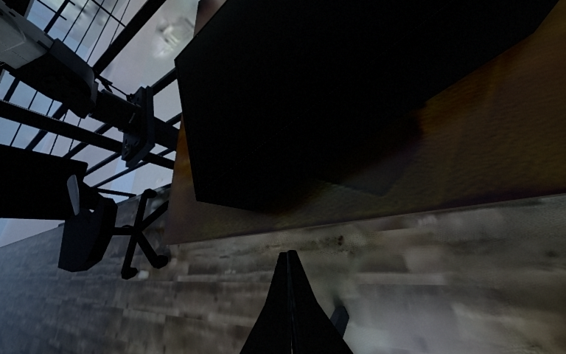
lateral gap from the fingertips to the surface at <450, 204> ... Right by 0.104 metres
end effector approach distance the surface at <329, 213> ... 0.046 metres
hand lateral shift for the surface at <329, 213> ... Right by 0.037 metres
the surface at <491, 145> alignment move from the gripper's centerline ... Right by 0.129 metres; up by 0.053 metres
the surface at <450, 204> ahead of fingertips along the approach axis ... 0.021 metres
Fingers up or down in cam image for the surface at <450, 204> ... Up
